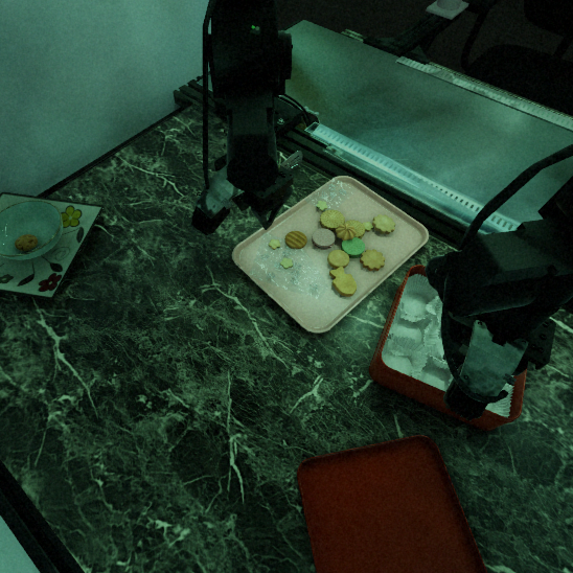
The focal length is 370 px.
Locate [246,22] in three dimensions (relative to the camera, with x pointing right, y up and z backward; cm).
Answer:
(-4.0, 25.8, -36.9)

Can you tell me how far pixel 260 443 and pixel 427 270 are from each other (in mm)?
307

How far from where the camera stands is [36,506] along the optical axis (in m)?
0.441

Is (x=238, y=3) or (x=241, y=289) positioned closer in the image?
(x=238, y=3)

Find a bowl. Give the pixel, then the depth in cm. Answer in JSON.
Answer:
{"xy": [32, 222], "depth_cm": 65.8}

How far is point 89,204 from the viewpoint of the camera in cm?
68.2

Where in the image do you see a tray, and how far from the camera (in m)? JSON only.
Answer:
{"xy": [363, 205], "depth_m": 0.725}

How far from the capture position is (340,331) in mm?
584

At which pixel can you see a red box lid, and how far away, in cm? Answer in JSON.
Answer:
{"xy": [417, 568], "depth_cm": 42.9}

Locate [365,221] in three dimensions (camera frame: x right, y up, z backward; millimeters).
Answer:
(146, 121, -704)

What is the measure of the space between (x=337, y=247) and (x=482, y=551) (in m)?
0.463

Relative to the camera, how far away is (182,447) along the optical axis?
1.591ft

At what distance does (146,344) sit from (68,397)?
0.414 ft

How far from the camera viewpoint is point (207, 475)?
1.538ft

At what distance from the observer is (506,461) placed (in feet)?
1.626

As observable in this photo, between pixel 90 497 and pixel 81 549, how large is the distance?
0.175ft

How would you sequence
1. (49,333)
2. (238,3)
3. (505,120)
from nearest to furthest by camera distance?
(238,3)
(49,333)
(505,120)

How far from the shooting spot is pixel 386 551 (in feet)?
1.429

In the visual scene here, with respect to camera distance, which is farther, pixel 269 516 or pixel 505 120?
pixel 505 120

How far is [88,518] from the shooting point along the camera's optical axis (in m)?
0.437

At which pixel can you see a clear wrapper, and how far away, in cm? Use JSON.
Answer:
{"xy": [288, 265], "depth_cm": 63.8}
